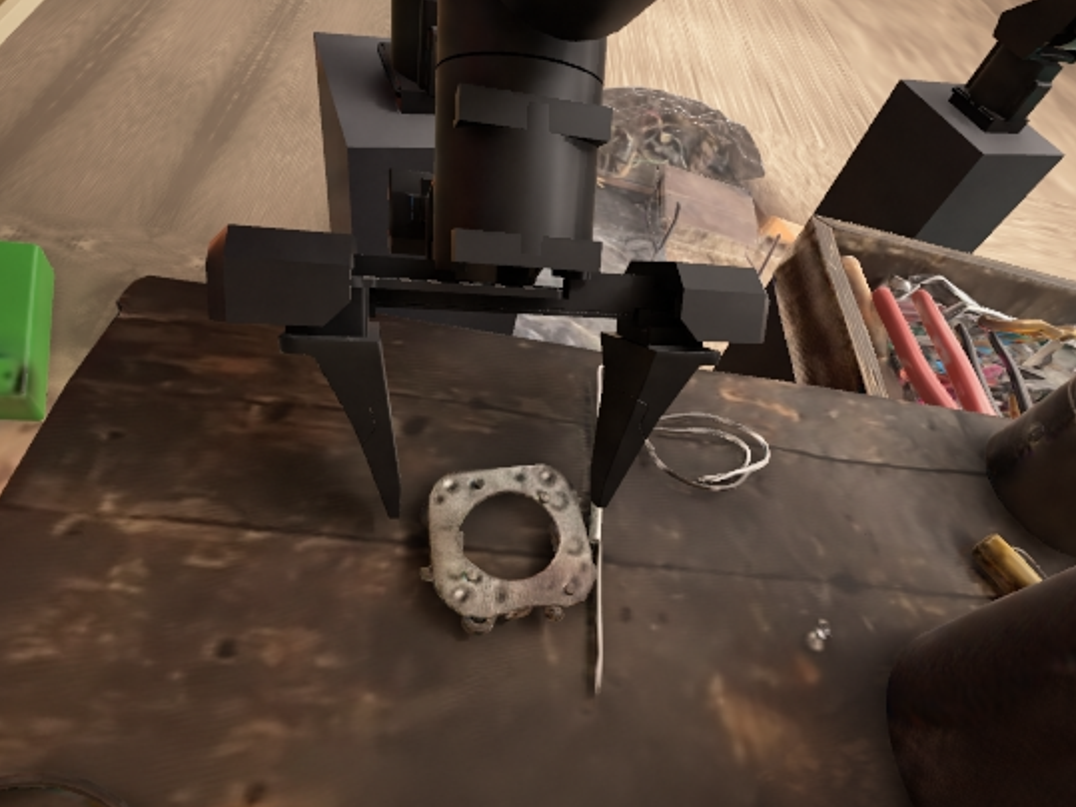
What's the minimum gripper opening that fits around the grey metal plate at (x=484, y=484)? A rough figure will do. Tell me briefly.
About 6 cm, judging by the image.
Quick one: the red handled pliers at (x=977, y=396) or the grey metal plate at (x=484, y=484), which is farther out from the camera? Tell me briefly.
The red handled pliers, I'd say.
